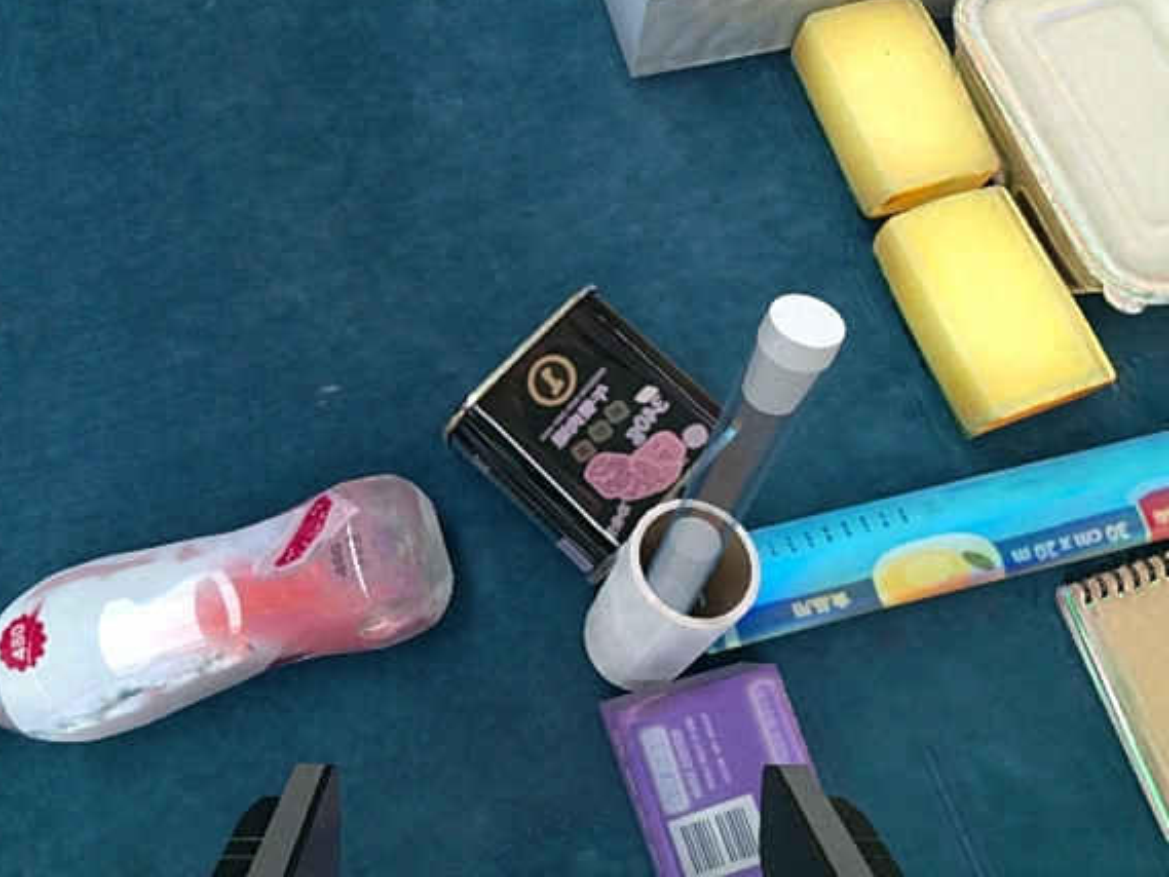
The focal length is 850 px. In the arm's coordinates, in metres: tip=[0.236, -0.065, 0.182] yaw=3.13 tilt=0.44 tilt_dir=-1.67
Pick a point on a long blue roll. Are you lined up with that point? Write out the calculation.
Long blue roll: pixel (911, 561)
Spot straight below the gripper: (504, 708)
Offset right in the image: about 0.166 m
Offset up in the image: about 0.060 m
Image right, in the arm's axes = (cos(yaw), sin(yaw)) = (cos(3.13), sin(3.13)) = (-1.000, 0.012)
Image up, in the arm's axes = (-sin(yaw), cos(yaw)) = (-0.012, -1.000)
Move = offset right * image right + offset up * image up = 0.166 * (-1.000, 0.012) + 0.060 * (-0.012, -1.000) = (-0.167, -0.058) m
New position = tip + move = (0.236, -0.065) + (-0.167, -0.058) = (0.069, -0.123) m
Length of the move = sqrt((-0.167)^2 + (-0.058)^2) = 0.177 m
Lined up (within 0.02 m)? 0.177 >= 0.02, so no
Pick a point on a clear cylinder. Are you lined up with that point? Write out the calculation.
Clear cylinder: pixel (752, 399)
Spot straight below the gripper: (504, 708)
Offset right in the image: about 0.062 m
Offset up in the image: about 0.092 m
Image right, in the arm's axes = (cos(yaw), sin(yaw)) = (cos(3.13), sin(3.13)) = (-1.000, 0.012)
Image up, in the arm's axes = (-sin(yaw), cos(yaw)) = (-0.012, -1.000)
Move = offset right * image right + offset up * image up = 0.062 * (-1.000, 0.012) + 0.092 * (-0.012, -1.000) = (-0.063, -0.091) m
New position = tip + move = (0.236, -0.065) + (-0.063, -0.091) = (0.173, -0.156) m
Length of the move = sqrt((-0.063)^2 + (-0.091)^2) = 0.111 m
Lined up (within 0.02 m)? 0.111 >= 0.02, so no
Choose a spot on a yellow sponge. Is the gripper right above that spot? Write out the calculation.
Yellow sponge: pixel (868, 93)
Spot straight below the gripper: (504, 708)
Offset right in the image: about 0.183 m
Offset up in the image: about 0.294 m
Image right, in the arm's axes = (cos(yaw), sin(yaw)) = (cos(3.13), sin(3.13)) = (-1.000, 0.012)
Image up, in the arm's axes = (-sin(yaw), cos(yaw)) = (-0.012, -1.000)
Move = offset right * image right + offset up * image up = 0.183 * (-1.000, 0.012) + 0.294 * (-0.012, -1.000) = (-0.187, -0.292) m
New position = tip + move = (0.236, -0.065) + (-0.187, -0.292) = (0.049, -0.357) m
Length of the move = sqrt((-0.187)^2 + (-0.292)^2) = 0.347 m
Lined up (within 0.02 m)? 0.347 >= 0.02, so no
